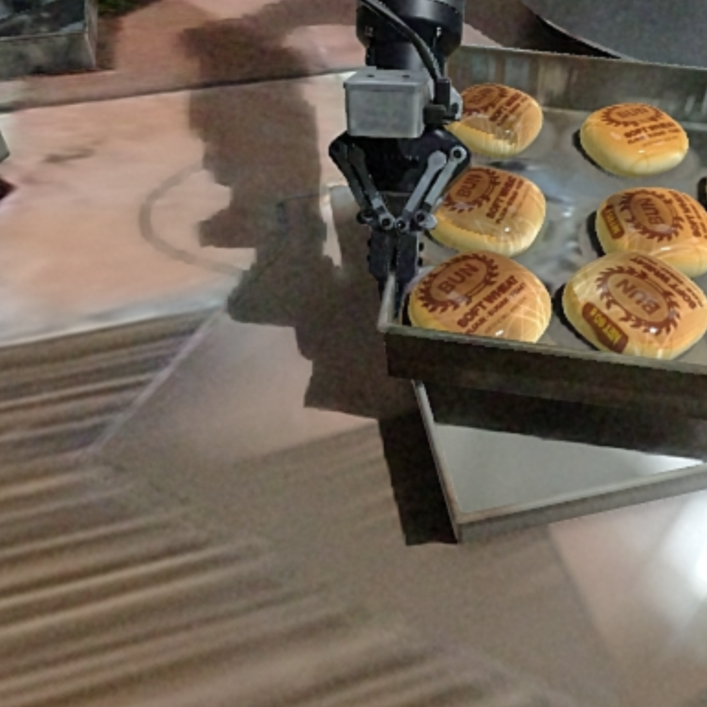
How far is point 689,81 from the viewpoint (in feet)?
1.879

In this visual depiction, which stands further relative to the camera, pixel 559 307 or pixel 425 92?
pixel 559 307

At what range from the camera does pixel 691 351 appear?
415mm

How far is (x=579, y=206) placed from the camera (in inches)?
20.58

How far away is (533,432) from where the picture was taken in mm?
458

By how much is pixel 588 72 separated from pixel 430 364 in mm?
407

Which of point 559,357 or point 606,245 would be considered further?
point 606,245

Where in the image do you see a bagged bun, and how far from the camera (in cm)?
(641, 296), 40.4 cm

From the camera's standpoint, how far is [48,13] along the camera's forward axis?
96.9cm

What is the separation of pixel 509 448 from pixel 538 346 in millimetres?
125

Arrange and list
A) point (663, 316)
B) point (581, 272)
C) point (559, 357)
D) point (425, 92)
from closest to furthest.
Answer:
point (425, 92)
point (559, 357)
point (663, 316)
point (581, 272)

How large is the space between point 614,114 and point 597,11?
0.249 m

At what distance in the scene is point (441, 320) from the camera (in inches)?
16.23

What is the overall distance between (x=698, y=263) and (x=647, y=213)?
2.22 inches

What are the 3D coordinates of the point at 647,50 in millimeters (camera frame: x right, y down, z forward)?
(360, -371, 686)

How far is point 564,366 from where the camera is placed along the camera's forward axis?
365 millimetres

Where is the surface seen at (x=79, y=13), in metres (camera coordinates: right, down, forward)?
(-0.419, -0.529, 0.967)

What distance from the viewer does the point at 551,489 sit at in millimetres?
428
